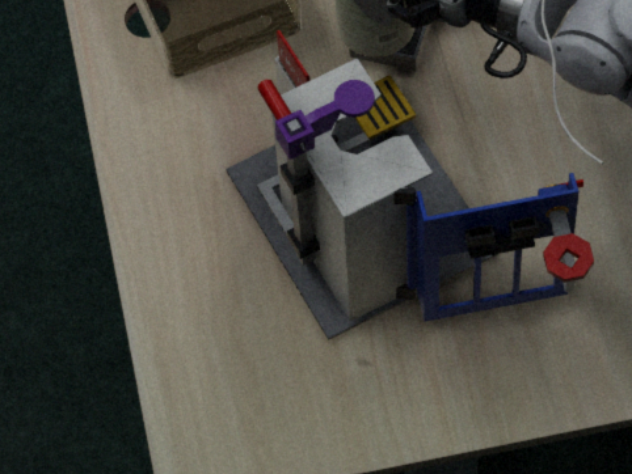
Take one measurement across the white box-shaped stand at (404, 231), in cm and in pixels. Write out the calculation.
True span ~ 32.1 cm
Opposite edges: (257, 153), (534, 301)
Span in pixels = sqrt((534 - 257)**2 + (301 - 153)**2) = 314 px
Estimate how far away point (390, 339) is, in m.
2.395
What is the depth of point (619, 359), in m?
2.358
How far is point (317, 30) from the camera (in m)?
2.585
